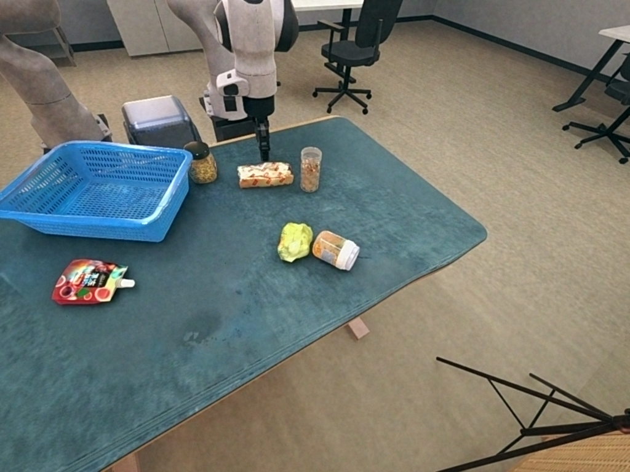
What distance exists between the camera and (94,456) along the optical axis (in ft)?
1.286

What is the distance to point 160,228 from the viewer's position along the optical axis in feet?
1.993

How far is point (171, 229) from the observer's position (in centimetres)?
66.6

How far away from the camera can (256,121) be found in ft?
2.163

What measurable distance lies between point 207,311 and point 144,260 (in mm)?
204

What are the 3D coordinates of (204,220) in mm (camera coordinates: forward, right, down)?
(691, -285, -39)

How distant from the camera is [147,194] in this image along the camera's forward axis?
729mm

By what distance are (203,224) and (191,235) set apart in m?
0.040

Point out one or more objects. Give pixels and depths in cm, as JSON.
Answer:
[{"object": "yellow pouch", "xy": [293, 235], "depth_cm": 61.7}, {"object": "clear jar", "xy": [311, 180], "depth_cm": 75.2}, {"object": "seed jar", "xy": [208, 164], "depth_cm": 73.9}, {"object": "blue basket", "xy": [51, 223], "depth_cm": 57.4}, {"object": "white-lidded jar", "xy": [325, 243], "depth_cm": 59.4}]

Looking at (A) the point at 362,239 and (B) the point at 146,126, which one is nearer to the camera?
(A) the point at 362,239

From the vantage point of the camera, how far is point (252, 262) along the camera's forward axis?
0.621m

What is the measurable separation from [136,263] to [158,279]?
70 mm

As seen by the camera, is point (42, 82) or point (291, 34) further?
point (42, 82)

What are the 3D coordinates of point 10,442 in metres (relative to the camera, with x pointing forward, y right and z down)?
(0.395, -0.451, 0.305)

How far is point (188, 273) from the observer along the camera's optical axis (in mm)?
592

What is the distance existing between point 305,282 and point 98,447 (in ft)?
1.376

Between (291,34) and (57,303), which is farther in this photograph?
(291,34)

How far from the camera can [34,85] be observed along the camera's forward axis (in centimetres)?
66.9
